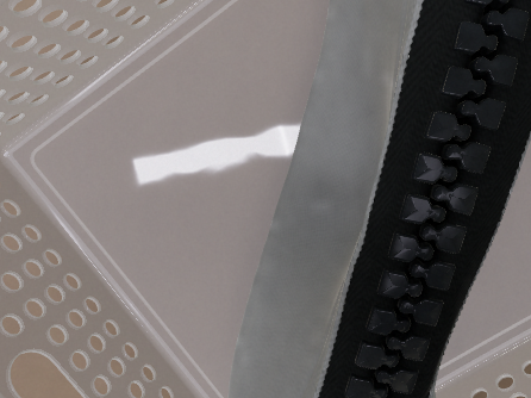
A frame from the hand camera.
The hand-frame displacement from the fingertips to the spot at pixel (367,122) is 0.02 m right, 0.03 m up and 0.08 m forward.
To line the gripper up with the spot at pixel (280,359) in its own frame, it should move 0.01 m left and 0.04 m down.
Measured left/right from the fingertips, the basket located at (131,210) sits 0.07 m left.
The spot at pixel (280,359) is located 0.06 m from the end effector's fingertips.
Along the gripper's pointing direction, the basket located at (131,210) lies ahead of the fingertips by 0.12 m.
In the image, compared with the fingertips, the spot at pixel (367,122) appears higher.
